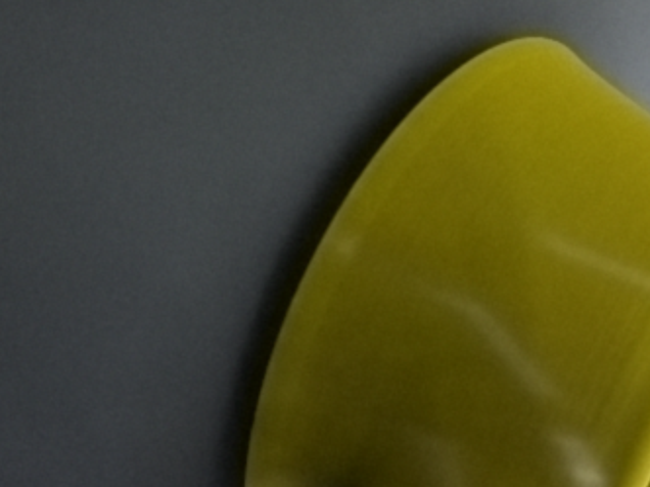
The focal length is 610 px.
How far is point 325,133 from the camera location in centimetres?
11.6

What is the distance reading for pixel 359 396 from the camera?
0.361 feet

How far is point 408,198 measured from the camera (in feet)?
0.376

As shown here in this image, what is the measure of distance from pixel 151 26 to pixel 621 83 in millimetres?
238

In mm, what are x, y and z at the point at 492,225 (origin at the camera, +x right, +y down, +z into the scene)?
(32, -3, 111)

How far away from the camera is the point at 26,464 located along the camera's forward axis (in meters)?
0.086

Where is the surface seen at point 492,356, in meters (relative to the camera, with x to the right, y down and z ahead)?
(0.030, 0.021, 0.105)

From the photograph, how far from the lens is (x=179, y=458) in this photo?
111mm

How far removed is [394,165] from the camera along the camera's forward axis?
11.7 centimetres

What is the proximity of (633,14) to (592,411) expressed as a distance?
20.0cm

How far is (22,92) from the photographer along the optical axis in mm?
72

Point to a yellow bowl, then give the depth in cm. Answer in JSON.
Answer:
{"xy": [406, 366], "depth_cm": 10.8}

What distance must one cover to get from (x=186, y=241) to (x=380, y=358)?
0.040 meters

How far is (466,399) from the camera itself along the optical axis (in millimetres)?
105

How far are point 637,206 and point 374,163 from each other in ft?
0.166
